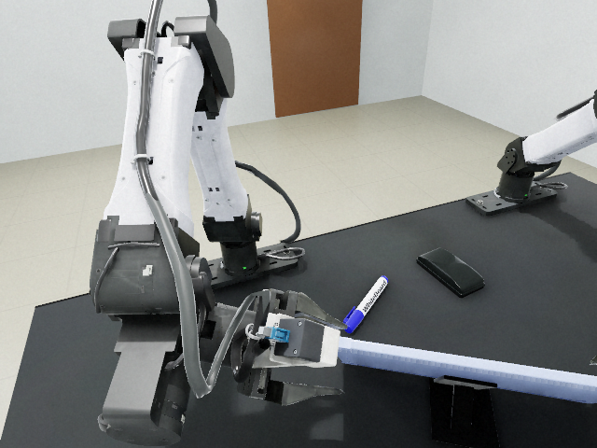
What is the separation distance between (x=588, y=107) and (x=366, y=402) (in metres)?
0.552

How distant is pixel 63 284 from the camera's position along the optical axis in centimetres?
187.3

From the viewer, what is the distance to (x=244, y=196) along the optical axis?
616 mm

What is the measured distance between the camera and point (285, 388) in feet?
1.213

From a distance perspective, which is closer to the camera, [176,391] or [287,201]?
[176,391]

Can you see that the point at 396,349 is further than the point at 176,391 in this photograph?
Yes

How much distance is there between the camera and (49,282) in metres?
1.889

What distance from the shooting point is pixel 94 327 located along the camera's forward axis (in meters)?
0.634

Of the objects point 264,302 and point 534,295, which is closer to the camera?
point 264,302

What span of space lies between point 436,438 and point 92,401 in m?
0.434

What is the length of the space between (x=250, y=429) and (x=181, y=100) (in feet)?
1.262

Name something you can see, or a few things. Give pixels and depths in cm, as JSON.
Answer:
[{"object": "black eraser", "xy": [461, 278], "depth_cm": 66.0}, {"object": "small white whiteboard", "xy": [557, 379], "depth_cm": 32.9}, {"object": "black stand", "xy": [467, 402], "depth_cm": 46.7}, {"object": "white marker", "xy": [380, 287], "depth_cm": 66.0}]

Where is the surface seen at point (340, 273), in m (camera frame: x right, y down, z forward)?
(0.074, 0.090, 0.715)

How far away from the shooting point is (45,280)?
190.2cm

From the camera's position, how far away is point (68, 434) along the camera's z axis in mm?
489

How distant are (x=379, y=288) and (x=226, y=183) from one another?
303 mm

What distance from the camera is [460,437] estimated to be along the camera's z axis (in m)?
0.461

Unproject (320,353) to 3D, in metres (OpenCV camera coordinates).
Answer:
(0.017, 0.102, 0.315)
